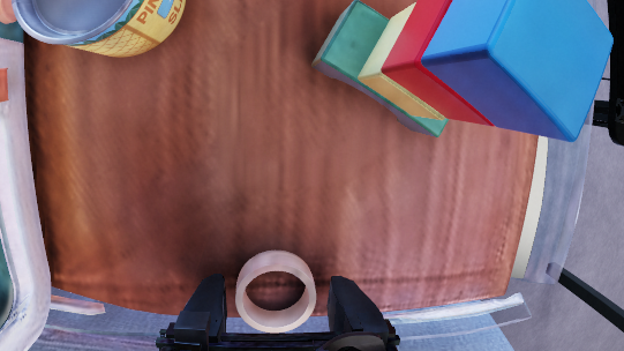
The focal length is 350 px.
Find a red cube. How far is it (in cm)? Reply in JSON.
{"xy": [430, 87], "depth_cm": 8.5}
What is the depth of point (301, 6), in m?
0.155
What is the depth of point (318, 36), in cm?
15.8
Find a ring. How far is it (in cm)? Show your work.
Position in the image: (270, 321)
Edges: (235, 291), (315, 291)
Size in pixels = 315 − 235 = 80 px
Physical size ≈ 4.0 cm
Distance = focal length × physical size ÷ size in pixels = 350 × 4.0 ÷ 80 = 17.5 cm
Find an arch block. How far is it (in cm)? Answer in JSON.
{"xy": [360, 29], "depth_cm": 12.8}
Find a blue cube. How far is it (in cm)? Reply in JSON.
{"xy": [509, 15], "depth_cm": 4.6}
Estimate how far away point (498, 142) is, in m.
0.169
